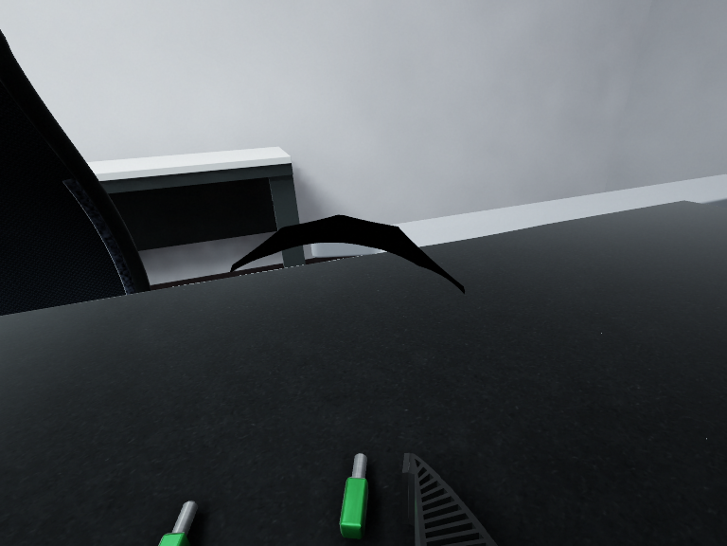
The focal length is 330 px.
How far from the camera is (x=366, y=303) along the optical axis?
249 millimetres

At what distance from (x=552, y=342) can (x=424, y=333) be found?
7.4 cm

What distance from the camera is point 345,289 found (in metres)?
0.272

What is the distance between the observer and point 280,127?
1.796 meters

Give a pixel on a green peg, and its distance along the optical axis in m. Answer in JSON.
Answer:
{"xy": [353, 526], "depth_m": 0.108}

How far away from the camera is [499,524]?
0.113 m

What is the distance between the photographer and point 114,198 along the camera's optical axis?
1611 millimetres

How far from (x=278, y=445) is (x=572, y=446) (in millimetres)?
123

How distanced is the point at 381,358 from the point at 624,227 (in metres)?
0.344

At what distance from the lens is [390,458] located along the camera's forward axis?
0.136m

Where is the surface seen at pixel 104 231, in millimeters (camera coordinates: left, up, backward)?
(387, 62, -497)

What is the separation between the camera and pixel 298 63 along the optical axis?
5.596ft

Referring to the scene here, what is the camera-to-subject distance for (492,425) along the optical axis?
14.8cm

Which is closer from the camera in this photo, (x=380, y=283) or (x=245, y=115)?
(x=380, y=283)

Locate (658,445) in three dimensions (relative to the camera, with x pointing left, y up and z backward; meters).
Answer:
(-0.120, -0.070, -0.135)

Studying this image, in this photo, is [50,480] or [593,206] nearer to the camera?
[50,480]

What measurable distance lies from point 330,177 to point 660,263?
1843 millimetres

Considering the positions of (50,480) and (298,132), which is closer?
(50,480)
